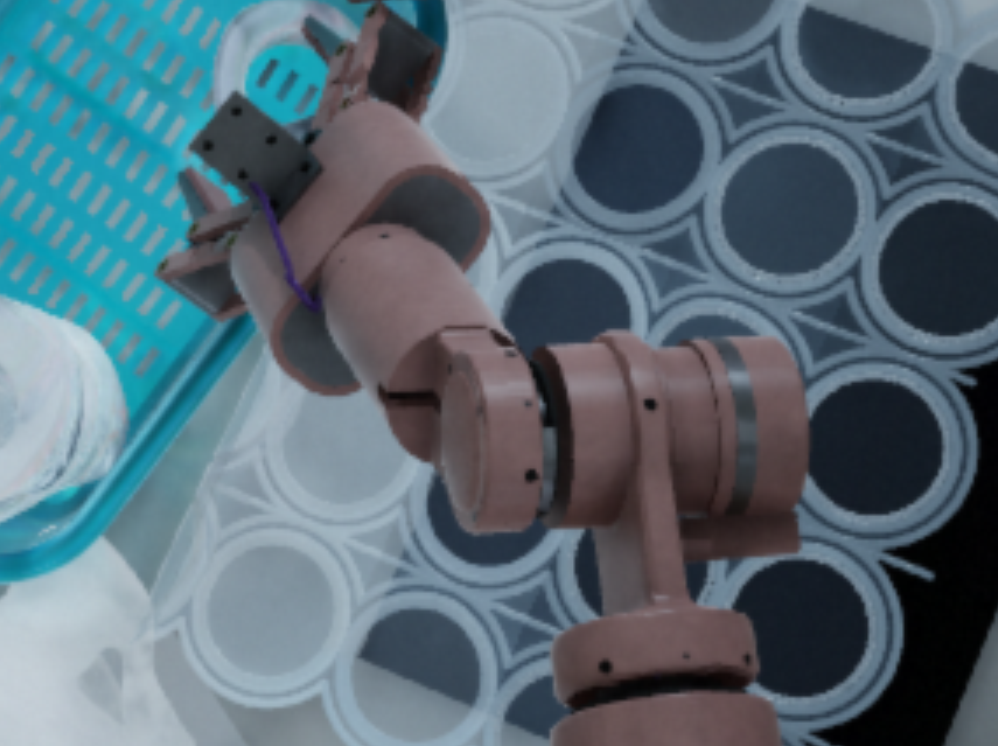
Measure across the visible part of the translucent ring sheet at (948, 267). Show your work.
True size ≈ 5.8 cm
Endpoints: (948, 192), (948, 343)
Size in pixels = 343 − 192 = 151 px
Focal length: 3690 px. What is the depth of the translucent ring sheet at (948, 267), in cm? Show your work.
Depth = focal length × true size / size in pixels = 3690 × 5.8 / 151 = 141.7 cm
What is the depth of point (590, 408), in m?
1.099
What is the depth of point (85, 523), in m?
1.405
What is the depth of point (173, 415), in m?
1.404
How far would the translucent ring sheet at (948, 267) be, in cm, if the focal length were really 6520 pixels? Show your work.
Depth = focal length × true size / size in pixels = 6520 × 5.8 / 151 = 250.4 cm
